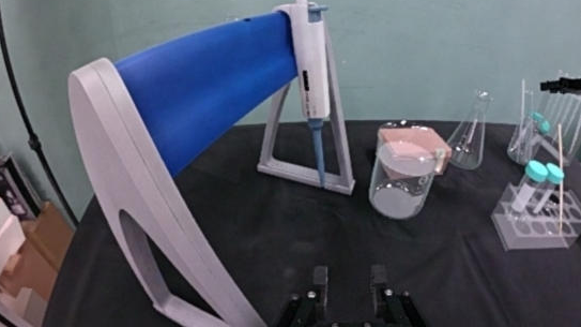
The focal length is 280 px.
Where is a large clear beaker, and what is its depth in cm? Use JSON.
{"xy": [418, 161], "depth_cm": 32.9}
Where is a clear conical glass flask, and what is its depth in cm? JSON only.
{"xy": [473, 144], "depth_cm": 48.2}
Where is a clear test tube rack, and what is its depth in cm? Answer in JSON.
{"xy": [541, 227], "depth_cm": 39.1}
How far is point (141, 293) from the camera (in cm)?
27.2
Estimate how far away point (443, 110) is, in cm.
99.4
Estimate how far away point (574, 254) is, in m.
0.35
